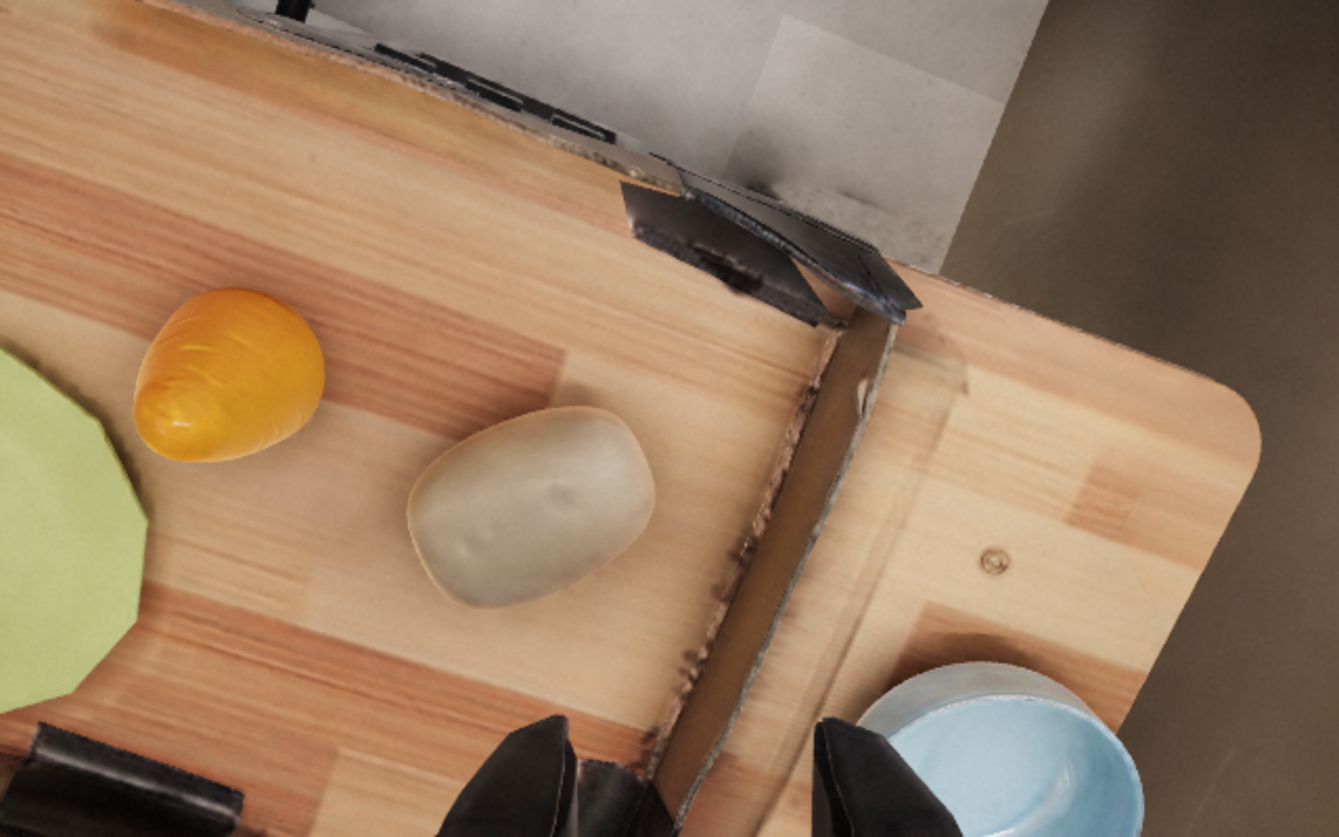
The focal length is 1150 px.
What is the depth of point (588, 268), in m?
0.265
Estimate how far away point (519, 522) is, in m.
0.240
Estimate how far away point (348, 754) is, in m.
0.297
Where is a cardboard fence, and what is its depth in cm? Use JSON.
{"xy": [693, 737], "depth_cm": 28.6}
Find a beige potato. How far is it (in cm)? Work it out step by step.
Position in the image: (588, 486)
Edge pixels: (420, 561), (641, 450)
Span in pixels = √((641 - 420)² + (561 - 450)²) = 247 px
Physical span ≈ 5.3 cm
Depth = focal length · physical span / span in pixels = 1150 · 5.3 / 247 = 24.7 cm
